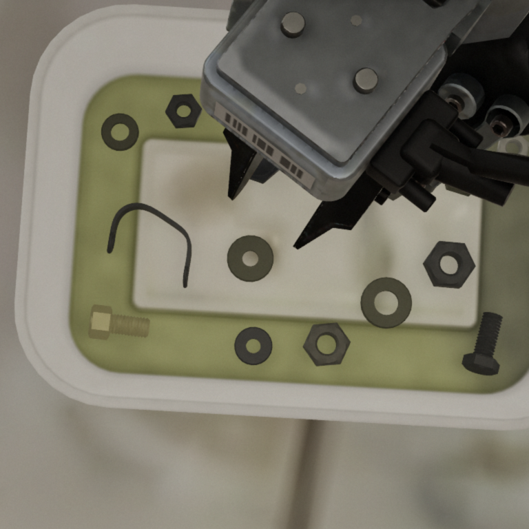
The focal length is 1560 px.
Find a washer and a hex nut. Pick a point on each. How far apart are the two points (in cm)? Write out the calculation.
Washer: at (254, 244), depth ≈ 53.1 cm
Hex nut: at (311, 338), depth ≈ 52.7 cm
Difference across the image ≈ 3.7 cm
Depth difference = 53.1 - 52.7 = 0.4 cm
Total distance = √(difference across the image² + depth difference²) = √(3.7² + 0.4²) = 3.7 cm
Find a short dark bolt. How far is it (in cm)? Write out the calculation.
Location: (490, 328)
Edges: (478, 373), (493, 312)
Size in pixels = √((493 - 478)² + (373 - 312)²) = 63 px
Actual size ≈ 2.1 cm
Distance = focal length · actual size / size in pixels = 1560 · 2.1 / 63 = 52.0 cm
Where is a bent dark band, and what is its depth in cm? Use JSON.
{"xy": [184, 233], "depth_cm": 52.5}
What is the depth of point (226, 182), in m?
0.536
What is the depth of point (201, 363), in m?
0.532
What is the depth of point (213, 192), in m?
0.535
